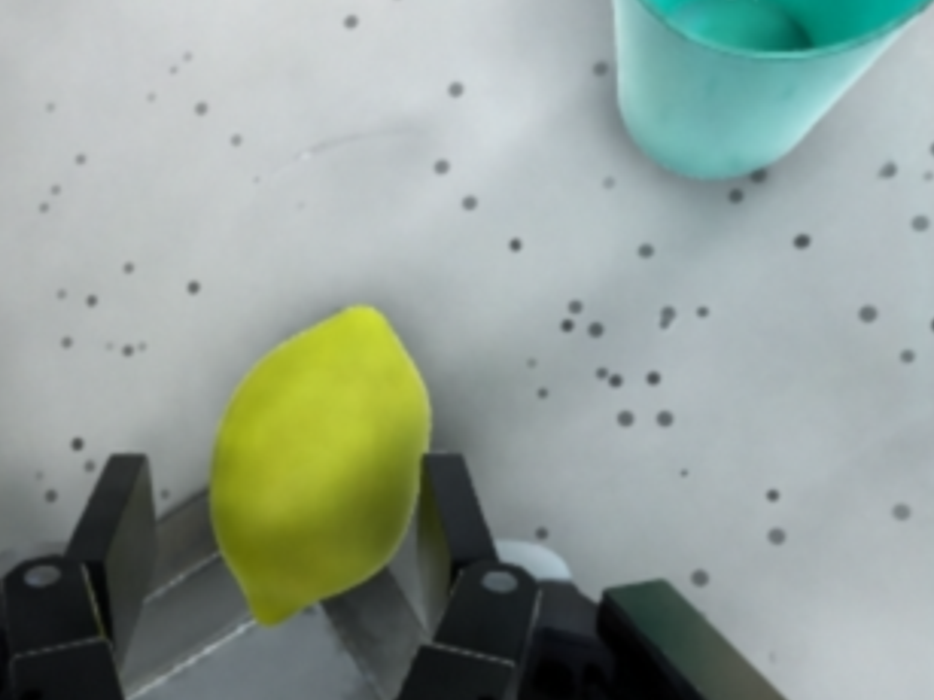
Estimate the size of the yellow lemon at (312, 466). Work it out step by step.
Actual size ~ 4.4 cm
Edge pixels: (210, 518), (428, 408)
Apparent size = sqrt((428 - 210)**2 + (518 - 408)**2) = 244 px
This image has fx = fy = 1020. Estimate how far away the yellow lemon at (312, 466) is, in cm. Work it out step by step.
Distance from the camera = focal length * actual size / apparent size = 1020 * 4.4 / 244 = 18.4 cm
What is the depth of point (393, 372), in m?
0.18
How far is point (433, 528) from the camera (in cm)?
16.2
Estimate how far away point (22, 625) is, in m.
0.13
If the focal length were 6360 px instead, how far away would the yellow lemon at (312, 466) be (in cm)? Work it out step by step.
Distance from the camera = focal length * actual size / apparent size = 6360 * 4.4 / 244 = 114.7 cm
